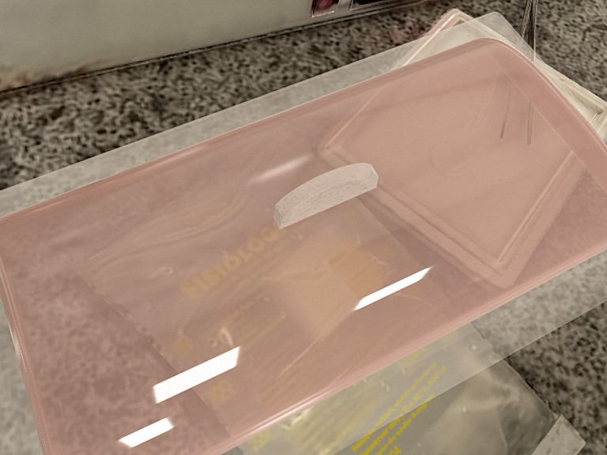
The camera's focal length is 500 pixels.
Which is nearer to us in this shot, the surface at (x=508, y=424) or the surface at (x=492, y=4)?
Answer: the surface at (x=508, y=424)
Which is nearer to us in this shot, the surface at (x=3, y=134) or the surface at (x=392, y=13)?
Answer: the surface at (x=3, y=134)
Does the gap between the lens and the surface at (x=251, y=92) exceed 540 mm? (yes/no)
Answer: no
